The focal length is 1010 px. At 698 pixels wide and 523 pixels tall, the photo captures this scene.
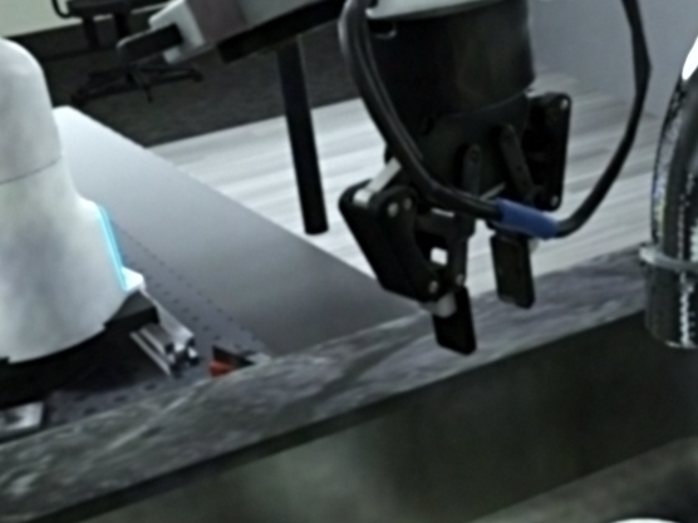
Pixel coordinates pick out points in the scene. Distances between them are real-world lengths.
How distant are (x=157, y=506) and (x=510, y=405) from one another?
0.745ft

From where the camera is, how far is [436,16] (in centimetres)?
39.7

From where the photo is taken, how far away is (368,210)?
419 millimetres

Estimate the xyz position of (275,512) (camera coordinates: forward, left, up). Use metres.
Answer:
(0.603, 0.043, -0.149)

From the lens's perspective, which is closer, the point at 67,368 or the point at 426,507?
the point at 426,507

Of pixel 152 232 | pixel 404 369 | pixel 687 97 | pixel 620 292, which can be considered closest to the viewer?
pixel 687 97

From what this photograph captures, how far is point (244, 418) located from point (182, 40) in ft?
0.830

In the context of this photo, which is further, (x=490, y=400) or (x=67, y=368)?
(x=67, y=368)

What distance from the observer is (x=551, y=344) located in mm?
639

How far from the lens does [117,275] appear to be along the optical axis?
2.845ft

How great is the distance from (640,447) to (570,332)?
0.117 metres

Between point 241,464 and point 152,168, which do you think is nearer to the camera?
point 241,464

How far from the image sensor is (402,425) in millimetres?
619

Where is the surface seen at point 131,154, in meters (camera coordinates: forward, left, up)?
(1.489, 0.319, 0.156)

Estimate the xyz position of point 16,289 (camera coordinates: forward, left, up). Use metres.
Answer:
(0.793, 0.258, -0.021)

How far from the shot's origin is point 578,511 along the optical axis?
684mm

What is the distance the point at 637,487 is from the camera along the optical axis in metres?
0.699

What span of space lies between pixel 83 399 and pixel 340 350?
260 millimetres

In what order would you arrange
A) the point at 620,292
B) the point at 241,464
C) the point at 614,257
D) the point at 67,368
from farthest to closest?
the point at 67,368
the point at 614,257
the point at 620,292
the point at 241,464

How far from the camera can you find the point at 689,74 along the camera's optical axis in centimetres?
20.8

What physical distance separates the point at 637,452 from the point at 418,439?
0.174m

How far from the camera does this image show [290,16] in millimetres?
458

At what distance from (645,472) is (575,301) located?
133mm
